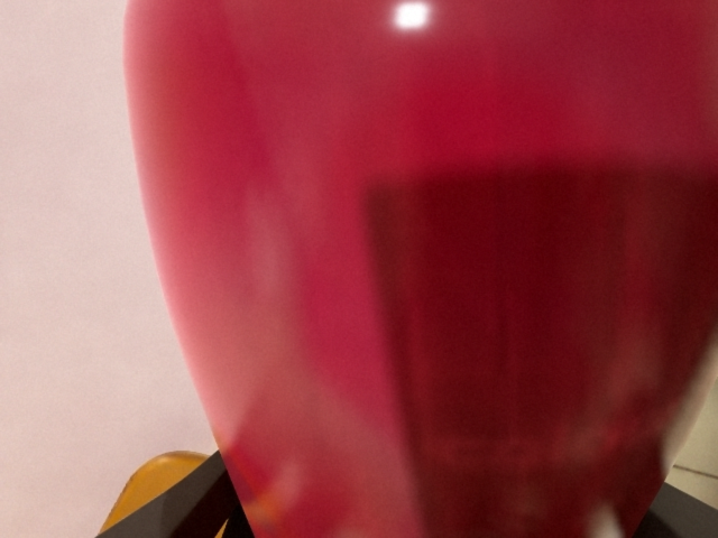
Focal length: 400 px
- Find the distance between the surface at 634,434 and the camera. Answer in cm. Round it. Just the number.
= 3
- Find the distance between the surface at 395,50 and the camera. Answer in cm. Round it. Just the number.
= 2
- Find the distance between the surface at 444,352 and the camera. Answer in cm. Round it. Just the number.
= 3
